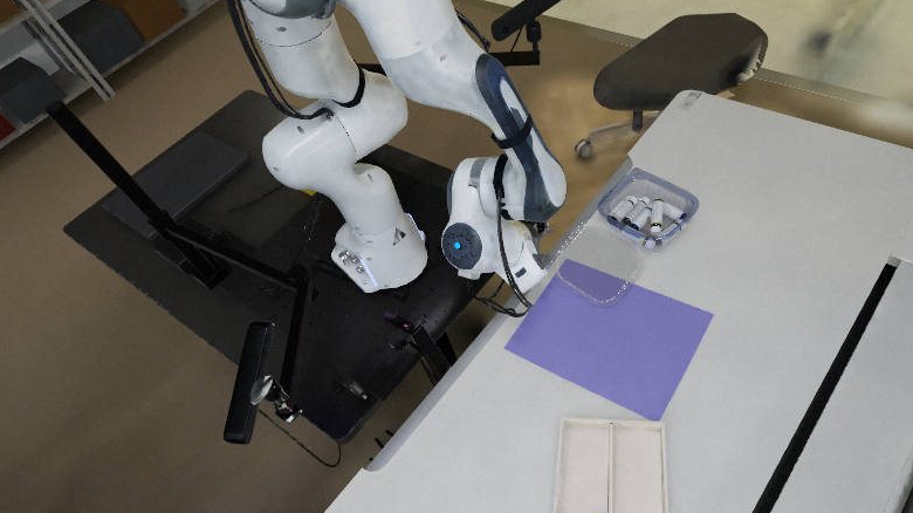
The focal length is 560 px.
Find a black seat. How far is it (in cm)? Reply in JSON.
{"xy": [725, 46], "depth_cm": 199.9}
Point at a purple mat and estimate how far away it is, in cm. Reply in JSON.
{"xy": [624, 360], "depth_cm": 107.4}
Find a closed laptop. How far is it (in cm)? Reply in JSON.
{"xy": [214, 157], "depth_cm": 158.3}
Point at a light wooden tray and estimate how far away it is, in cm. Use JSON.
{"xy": [631, 494], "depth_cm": 93.9}
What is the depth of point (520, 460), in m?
1.00
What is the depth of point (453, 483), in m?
1.00
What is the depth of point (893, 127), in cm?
221.9
